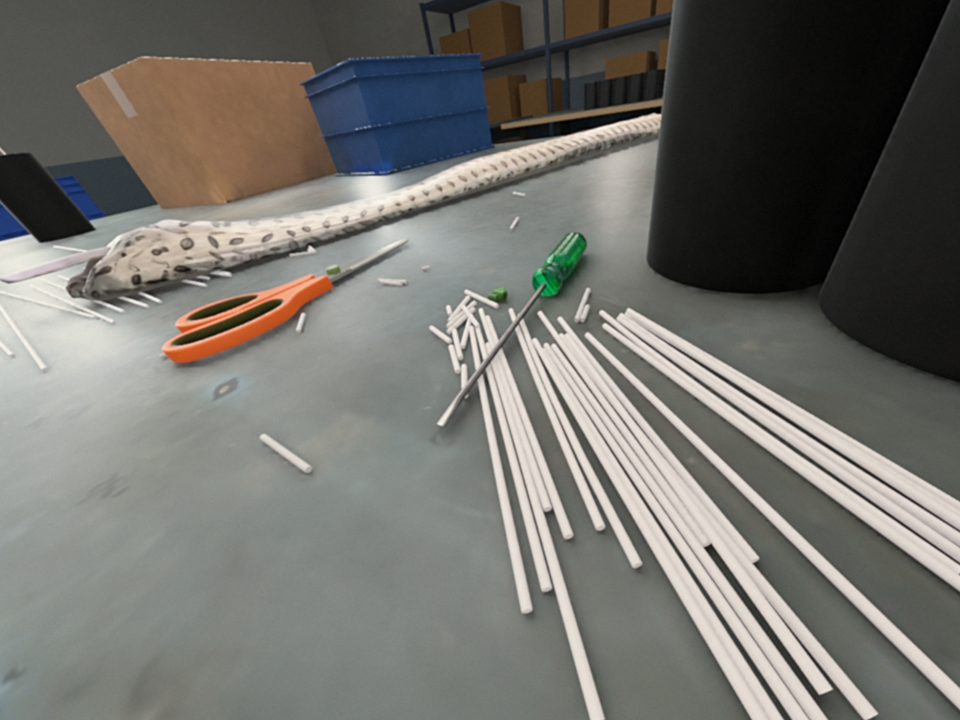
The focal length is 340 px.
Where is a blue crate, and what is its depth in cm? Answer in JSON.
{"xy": [407, 101], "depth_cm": 82.4}
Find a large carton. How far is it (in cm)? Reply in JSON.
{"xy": [145, 110], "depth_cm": 76.5}
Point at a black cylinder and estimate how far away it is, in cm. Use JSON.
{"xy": [28, 177], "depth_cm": 68.5}
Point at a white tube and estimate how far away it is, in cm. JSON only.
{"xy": [921, 553], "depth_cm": 7.2}
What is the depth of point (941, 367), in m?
0.109
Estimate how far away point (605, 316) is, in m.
0.166
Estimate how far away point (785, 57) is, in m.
0.118
